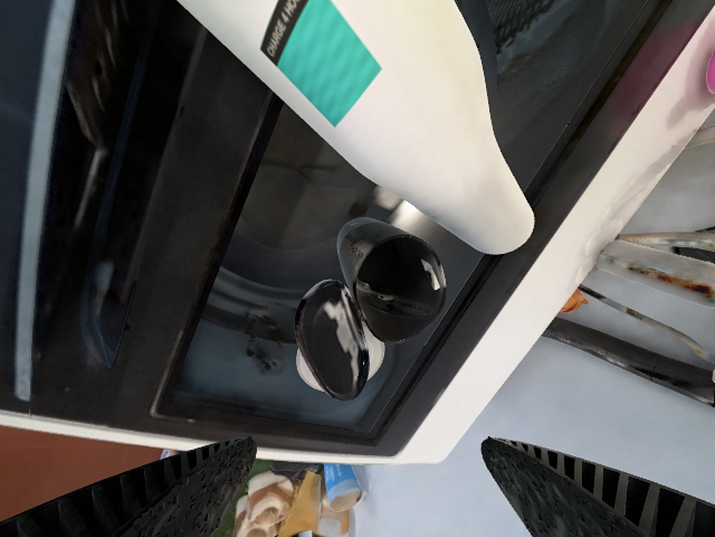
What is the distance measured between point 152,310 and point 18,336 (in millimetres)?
80

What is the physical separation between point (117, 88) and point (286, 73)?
0.461ft

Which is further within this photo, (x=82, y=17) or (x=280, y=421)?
(x=280, y=421)

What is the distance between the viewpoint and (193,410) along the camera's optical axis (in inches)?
7.75

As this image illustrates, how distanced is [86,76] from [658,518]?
0.278 m

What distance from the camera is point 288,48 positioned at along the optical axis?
81 mm

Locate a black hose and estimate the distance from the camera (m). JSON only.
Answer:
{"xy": [628, 355], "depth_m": 0.310}

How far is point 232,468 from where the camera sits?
6.5 cm

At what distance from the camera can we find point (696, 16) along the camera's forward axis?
179 millimetres

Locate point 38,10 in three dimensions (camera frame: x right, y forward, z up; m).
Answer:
(-0.150, 0.107, 0.121)

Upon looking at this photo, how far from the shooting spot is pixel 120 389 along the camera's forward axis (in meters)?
0.171

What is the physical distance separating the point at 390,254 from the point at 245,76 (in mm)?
145

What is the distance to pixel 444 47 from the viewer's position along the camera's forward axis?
0.084m

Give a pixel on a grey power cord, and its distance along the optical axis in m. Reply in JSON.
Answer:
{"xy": [692, 346], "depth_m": 0.236}

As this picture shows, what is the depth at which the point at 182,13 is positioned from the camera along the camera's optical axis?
0.133 metres

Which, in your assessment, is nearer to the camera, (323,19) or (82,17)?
(323,19)

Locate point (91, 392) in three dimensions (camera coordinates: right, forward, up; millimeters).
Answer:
(-196, 168, -91)

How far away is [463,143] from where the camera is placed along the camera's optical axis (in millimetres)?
101

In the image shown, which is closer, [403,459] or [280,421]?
[280,421]
